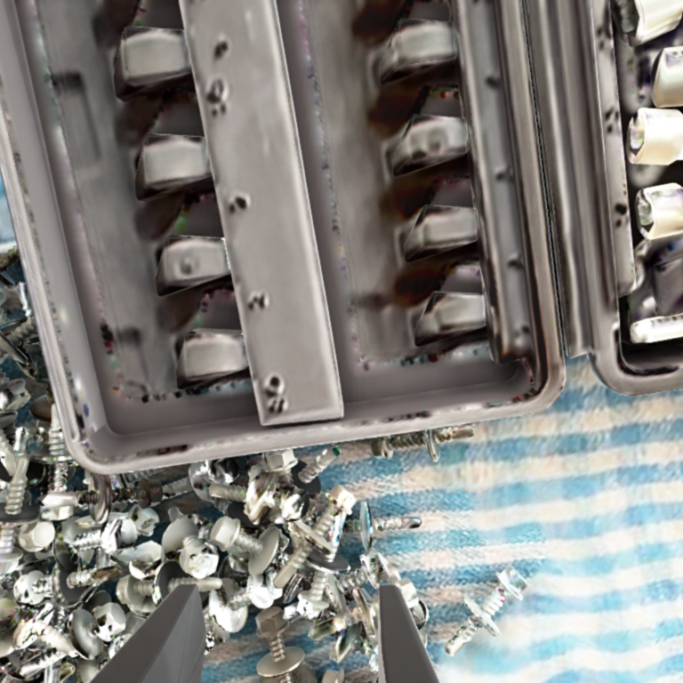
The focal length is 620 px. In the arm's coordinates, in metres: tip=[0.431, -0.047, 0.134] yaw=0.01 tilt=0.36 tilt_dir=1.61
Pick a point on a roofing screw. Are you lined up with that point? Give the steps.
Roofing screw: at (26, 632)
Spot straight below the gripper: (324, 465)
Gap right in the picture ≈ -0.081 m
Gap up in the picture ≈ -0.044 m
Picture right, in the arm's axes = (cos(yaw), sin(yaw)) = (cos(0.01), sin(0.01)) = (1.000, 0.010)
Picture up, in the arm's axes = (-sin(yaw), cos(yaw)) = (-0.010, 1.000)
Move = gap right × picture right + gap up × picture up = -0.081 × (1.000, 0.010) + (-0.044) × (-0.010, 1.000) = (-0.081, -0.045) m
Goal = tip + move = (0.431, -0.047) + (-0.081, -0.045) = (0.350, -0.092) m
Distance to move = √((-0.081)² + (-0.045)²) = 0.093 m
Lined up (within 0.02 m)? 0.093 ≥ 0.02, so no
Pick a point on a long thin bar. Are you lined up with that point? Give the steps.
Long thin bar: at (681, 321)
Spot straight below the gripper: (324, 465)
Gap right in the picture ≈ 0.089 m
Gap up in the picture ≈ 0.043 m
Picture right, in the arm's axes = (cos(yaw), sin(yaw)) = (cos(0.01), sin(0.01)) = (1.000, 0.010)
Picture up, in the arm's axes = (-sin(yaw), cos(yaw)) = (-0.010, 1.000)
Move = gap right × picture right + gap up × picture up = 0.089 × (1.000, 0.010) + 0.043 × (-0.010, 1.000) = (0.089, 0.044) m
Goal = tip + move = (0.431, -0.047) + (0.089, 0.044) = (0.520, -0.003) m
Distance to move = √(0.089² + 0.044²) = 0.099 m
Lined up (within 0.02 m)? 0.099 ≥ 0.02, so no
